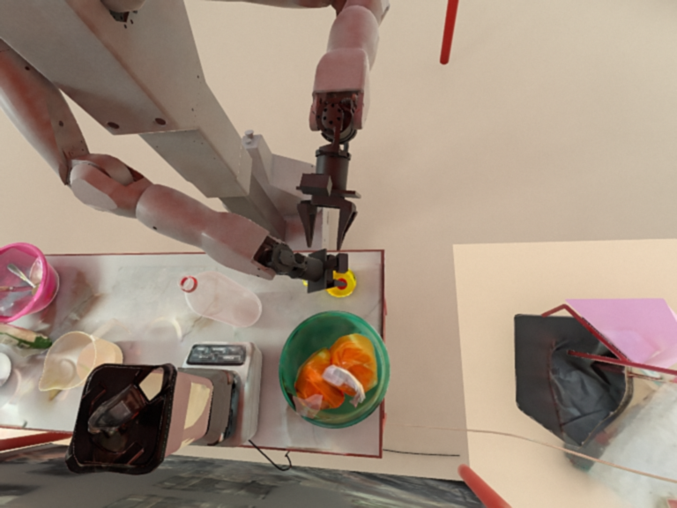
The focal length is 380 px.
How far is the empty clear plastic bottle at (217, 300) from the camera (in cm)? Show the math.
True size ≈ 10.1 cm
Edges: (212, 319), (226, 276)
Apparent size = √((226 − 212)² + (319 − 276)²) = 45 px
Distance = focal length × true size / apparent size = 380 × 10.1 / 45 = 85.3 cm
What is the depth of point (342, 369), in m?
0.885
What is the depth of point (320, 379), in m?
0.913
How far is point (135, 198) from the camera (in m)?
0.822
